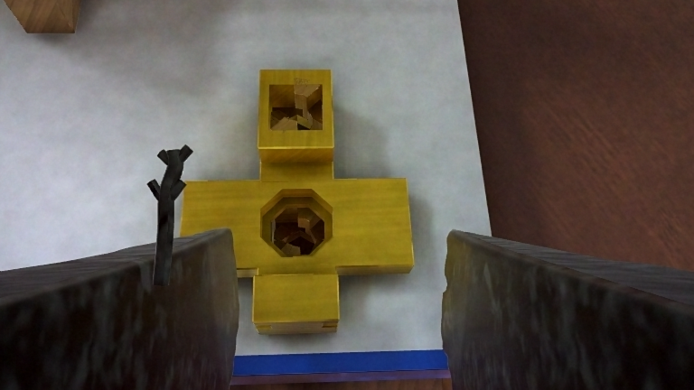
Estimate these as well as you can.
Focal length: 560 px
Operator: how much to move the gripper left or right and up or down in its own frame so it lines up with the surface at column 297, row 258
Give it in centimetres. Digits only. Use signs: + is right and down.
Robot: -0.9, 1.6
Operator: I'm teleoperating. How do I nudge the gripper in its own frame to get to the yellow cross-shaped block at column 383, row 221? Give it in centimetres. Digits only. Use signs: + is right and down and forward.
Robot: 0.8, 1.1, 3.9
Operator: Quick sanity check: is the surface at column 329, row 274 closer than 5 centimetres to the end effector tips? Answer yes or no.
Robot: yes
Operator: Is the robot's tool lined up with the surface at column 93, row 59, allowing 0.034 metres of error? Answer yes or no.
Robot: no
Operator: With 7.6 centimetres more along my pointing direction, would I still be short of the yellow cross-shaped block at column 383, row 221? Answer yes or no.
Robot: no
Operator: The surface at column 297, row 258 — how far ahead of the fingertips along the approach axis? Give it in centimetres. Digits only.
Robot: 3.2
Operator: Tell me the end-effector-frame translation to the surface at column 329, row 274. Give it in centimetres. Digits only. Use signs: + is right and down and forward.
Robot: -0.3, 1.5, 2.4
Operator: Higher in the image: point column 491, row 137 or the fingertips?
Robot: point column 491, row 137
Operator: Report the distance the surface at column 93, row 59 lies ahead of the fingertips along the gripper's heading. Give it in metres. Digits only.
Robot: 0.073
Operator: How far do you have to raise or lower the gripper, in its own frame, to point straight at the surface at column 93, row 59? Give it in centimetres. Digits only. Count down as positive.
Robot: -1.7
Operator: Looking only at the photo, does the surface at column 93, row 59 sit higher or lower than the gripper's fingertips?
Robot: higher
